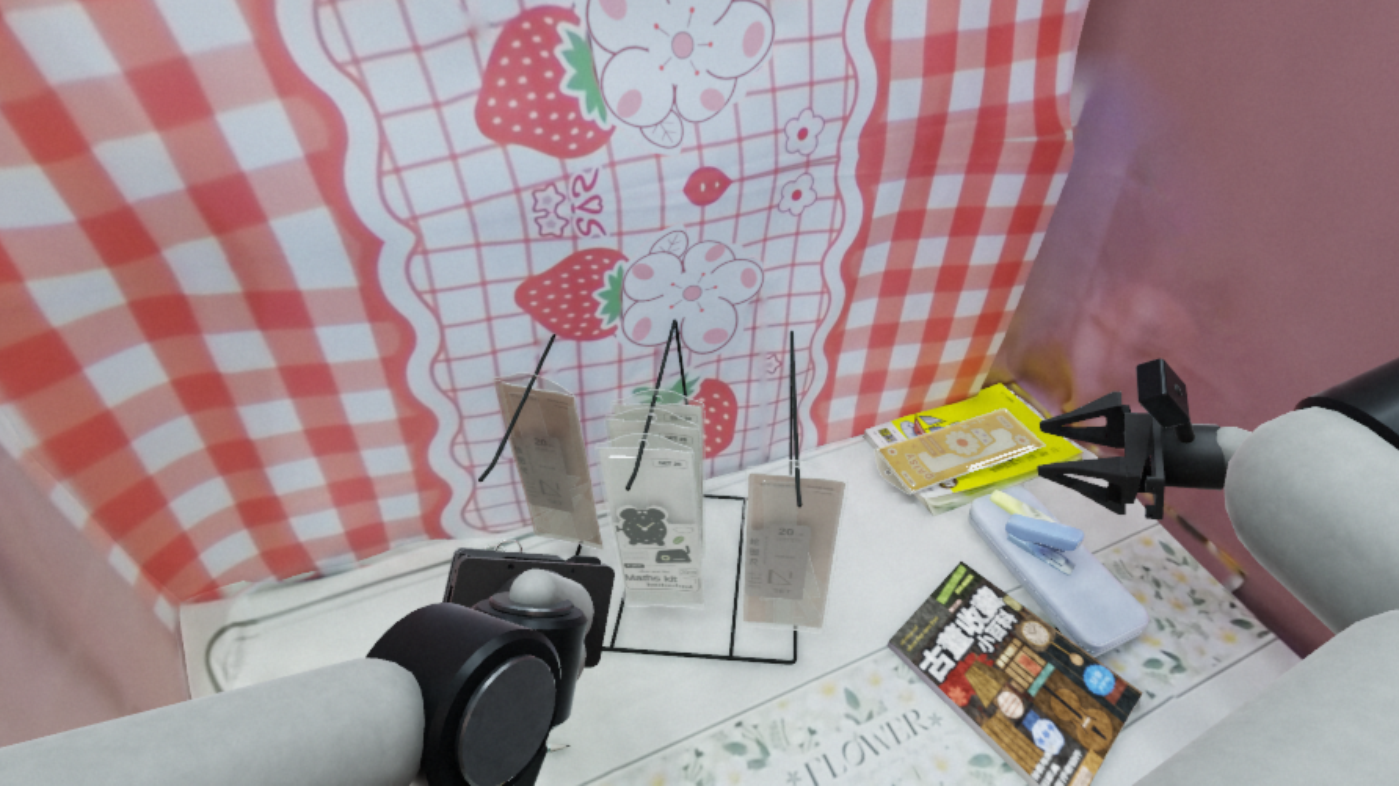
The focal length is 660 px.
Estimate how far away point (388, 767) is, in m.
0.219
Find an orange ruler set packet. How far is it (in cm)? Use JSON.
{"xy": [912, 469], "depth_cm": 86.9}
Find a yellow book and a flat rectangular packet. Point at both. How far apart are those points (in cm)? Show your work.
Yellow book: at (918, 422), depth ~ 96.0 cm
Flat rectangular packet: at (811, 534), depth ~ 57.5 cm
Offset across the image ~ 19.6 cm
Depth offset = 96.0 - 57.5 = 38.5 cm
Distance = sqrt(offset across the image**2 + depth offset**2) = sqrt(19.6**2 + 38.5**2) = 43.2 cm
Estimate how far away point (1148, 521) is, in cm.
83.7
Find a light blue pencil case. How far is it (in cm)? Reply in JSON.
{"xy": [1098, 625], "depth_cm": 68.7}
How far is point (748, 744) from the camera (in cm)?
61.4
